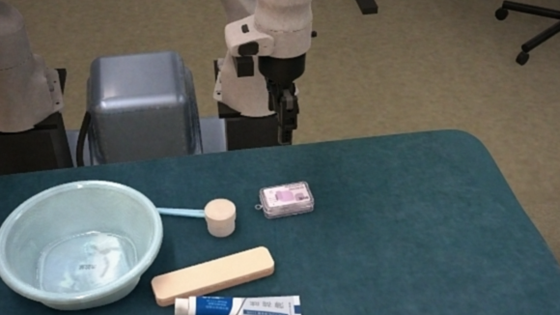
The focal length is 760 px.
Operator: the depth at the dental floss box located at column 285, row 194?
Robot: 1.39 m
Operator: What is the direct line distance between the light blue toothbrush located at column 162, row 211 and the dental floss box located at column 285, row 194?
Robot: 0.22 m
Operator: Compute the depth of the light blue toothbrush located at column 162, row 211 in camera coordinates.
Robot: 1.38 m
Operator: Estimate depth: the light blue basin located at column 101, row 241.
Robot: 1.33 m
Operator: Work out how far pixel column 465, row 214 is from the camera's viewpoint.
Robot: 1.39 m
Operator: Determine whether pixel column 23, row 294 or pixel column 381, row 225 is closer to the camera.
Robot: pixel column 23, row 294
